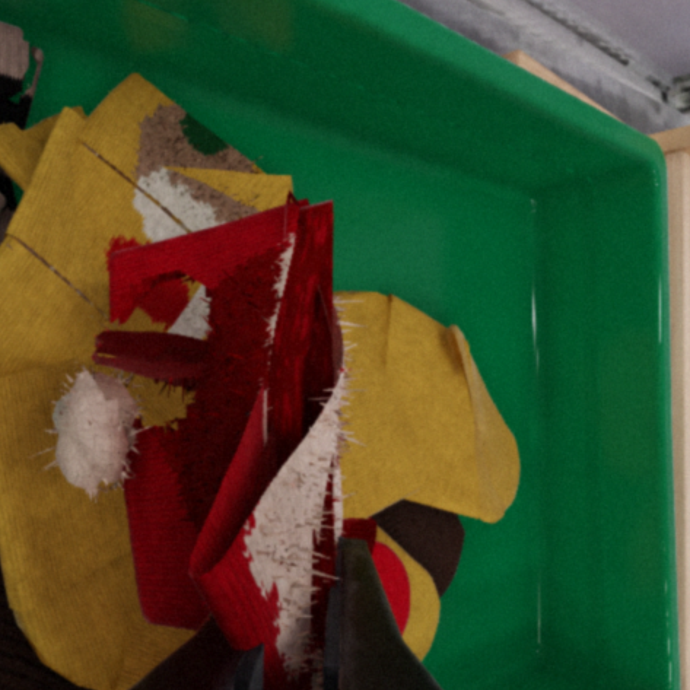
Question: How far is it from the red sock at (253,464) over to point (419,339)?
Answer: About 17.4 cm

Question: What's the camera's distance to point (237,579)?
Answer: About 7.8 cm

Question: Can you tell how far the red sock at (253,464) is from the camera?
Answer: About 9.6 cm

